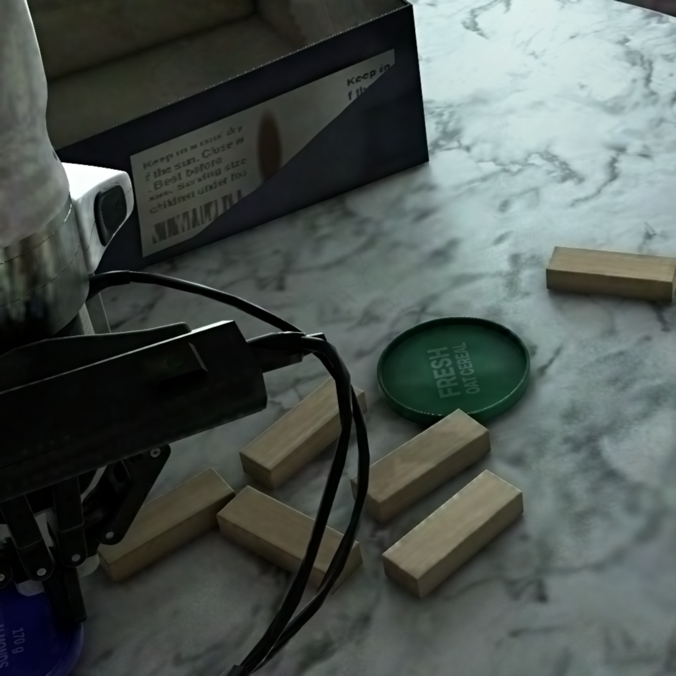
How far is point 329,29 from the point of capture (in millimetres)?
1020

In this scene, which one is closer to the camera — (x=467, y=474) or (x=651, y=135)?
(x=467, y=474)

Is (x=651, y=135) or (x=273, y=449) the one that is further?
(x=651, y=135)

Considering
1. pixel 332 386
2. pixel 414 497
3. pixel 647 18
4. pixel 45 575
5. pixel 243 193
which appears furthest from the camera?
pixel 647 18

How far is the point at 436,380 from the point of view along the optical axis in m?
0.750

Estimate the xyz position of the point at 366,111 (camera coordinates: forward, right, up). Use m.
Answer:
(0.895, 0.019, 0.154)

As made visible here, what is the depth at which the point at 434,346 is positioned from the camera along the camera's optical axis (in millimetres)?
773

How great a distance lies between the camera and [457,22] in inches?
43.22

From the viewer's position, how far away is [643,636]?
1.979ft

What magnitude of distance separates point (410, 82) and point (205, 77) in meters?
0.242

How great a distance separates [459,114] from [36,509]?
51.3 centimetres

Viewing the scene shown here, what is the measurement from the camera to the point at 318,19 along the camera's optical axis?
1033 millimetres

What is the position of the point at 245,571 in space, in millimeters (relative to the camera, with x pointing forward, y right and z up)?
(666, -47, -118)

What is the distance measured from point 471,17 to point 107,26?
12.02 inches

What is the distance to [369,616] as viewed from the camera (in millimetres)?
633

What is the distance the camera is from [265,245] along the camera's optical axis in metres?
0.886

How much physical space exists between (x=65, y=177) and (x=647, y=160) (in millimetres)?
504
